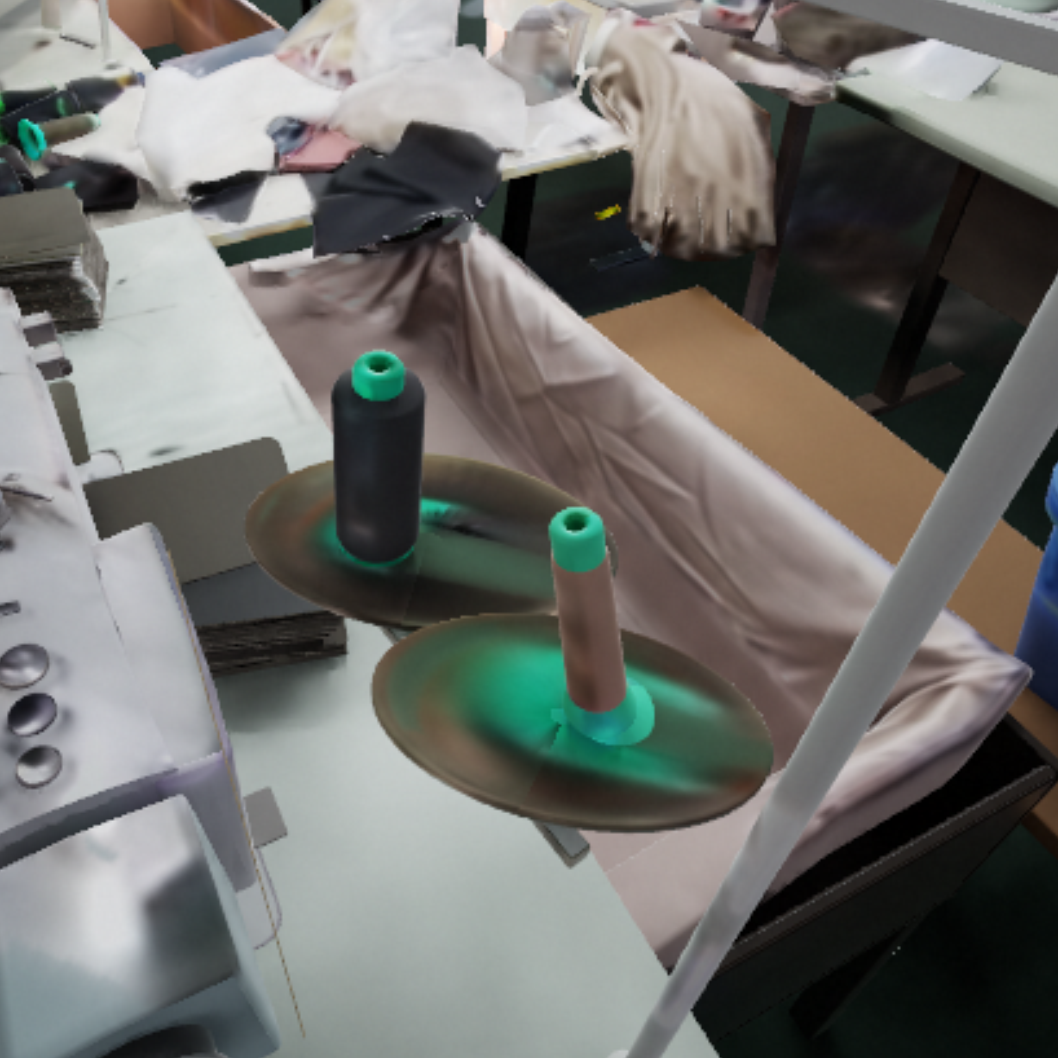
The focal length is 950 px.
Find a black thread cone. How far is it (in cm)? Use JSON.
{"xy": [363, 397], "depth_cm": 45.3}
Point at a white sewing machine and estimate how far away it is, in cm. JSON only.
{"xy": [60, 960], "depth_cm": 40.6}
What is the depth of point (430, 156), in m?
1.53
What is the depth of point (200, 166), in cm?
145.9
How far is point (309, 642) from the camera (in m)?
0.75
